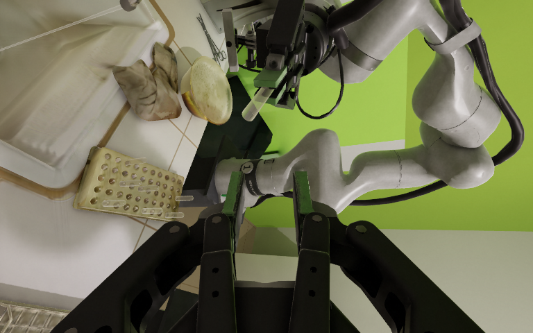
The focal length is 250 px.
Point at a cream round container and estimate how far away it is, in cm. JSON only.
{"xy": [204, 94], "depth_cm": 72.1}
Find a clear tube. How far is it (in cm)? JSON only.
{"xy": [265, 91], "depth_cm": 23.3}
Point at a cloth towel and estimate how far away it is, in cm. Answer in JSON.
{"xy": [160, 84], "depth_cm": 58.8}
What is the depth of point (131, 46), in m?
0.600
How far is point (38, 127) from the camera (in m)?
0.456
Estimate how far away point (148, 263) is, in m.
0.099
